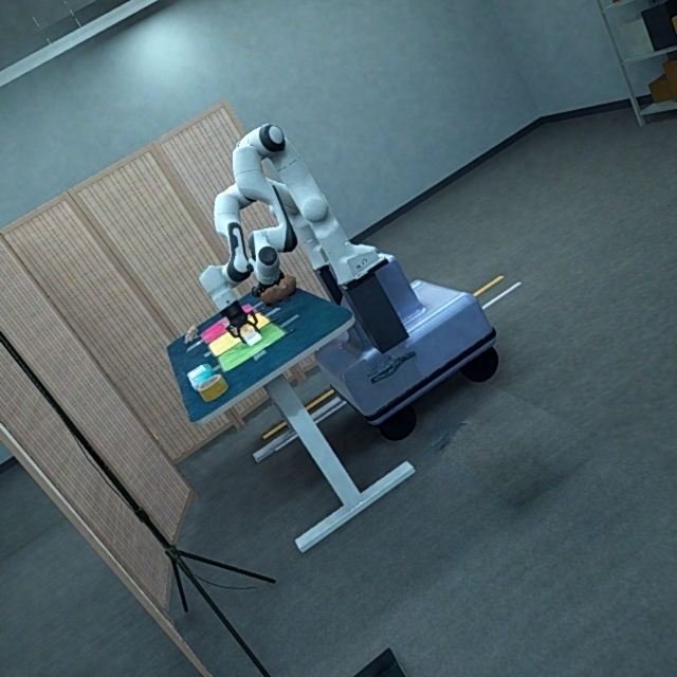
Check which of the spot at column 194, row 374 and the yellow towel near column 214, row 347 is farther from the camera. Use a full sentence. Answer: As for the spot at column 194, row 374 and the yellow towel near column 214, row 347, the farther away is the yellow towel near column 214, row 347.
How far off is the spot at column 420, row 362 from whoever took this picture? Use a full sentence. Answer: The distance from the camera to the spot at column 420, row 362 is 9.6ft.
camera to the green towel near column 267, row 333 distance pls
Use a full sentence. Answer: The camera sees the green towel near column 267, row 333 at a depth of 9.0ft.
